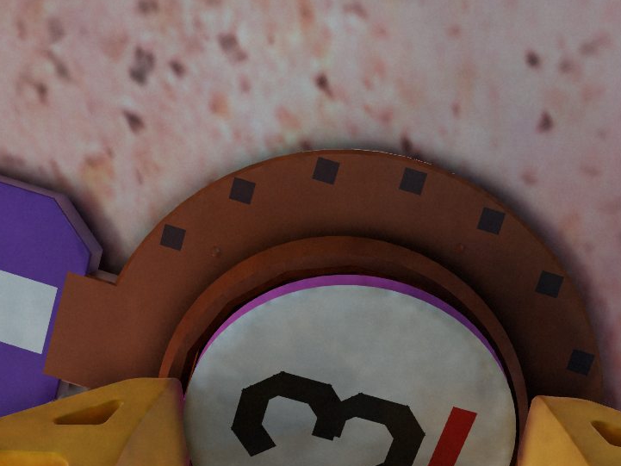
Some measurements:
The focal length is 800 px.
Input: what is distance of the surface at x=481, y=373 to the camera
(in millimetres)
Output: 91
Input: What distance is the surface at x=232, y=419 from the camera at? (in millimetres)
Output: 95
Input: Tell me the distance from the camera to the surface at x=428, y=344. (in millimetres)
Output: 90
Input: depth from camera for the surface at x=348, y=353
(in millimetres)
Output: 91
